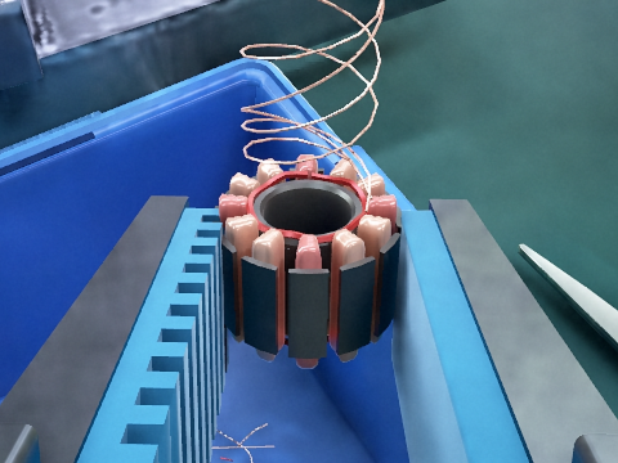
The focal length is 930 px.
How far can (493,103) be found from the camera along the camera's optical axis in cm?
28.2

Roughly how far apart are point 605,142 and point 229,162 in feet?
0.39

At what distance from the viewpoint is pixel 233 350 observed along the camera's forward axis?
8.86 inches

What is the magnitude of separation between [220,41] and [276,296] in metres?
0.18

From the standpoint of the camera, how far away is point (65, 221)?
0.20 metres

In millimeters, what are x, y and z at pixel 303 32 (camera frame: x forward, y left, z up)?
(260, 2, 56)

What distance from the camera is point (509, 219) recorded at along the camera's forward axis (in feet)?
0.83

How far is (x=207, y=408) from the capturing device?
72 mm

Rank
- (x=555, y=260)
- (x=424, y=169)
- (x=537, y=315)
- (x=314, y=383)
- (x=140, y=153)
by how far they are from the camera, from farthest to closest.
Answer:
1. (x=424, y=169)
2. (x=555, y=260)
3. (x=314, y=383)
4. (x=140, y=153)
5. (x=537, y=315)

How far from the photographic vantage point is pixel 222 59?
252 millimetres

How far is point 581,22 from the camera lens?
0.30m

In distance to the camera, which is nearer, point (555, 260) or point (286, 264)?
point (286, 264)

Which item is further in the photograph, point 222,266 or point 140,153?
point 140,153

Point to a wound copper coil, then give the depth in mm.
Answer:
[299,243], 79 mm

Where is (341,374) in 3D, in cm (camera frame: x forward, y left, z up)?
(20.9, -0.7, -3.2)

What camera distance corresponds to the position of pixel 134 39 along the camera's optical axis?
0.23 metres

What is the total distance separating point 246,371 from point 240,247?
5.67 inches

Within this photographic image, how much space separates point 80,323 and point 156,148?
142 millimetres
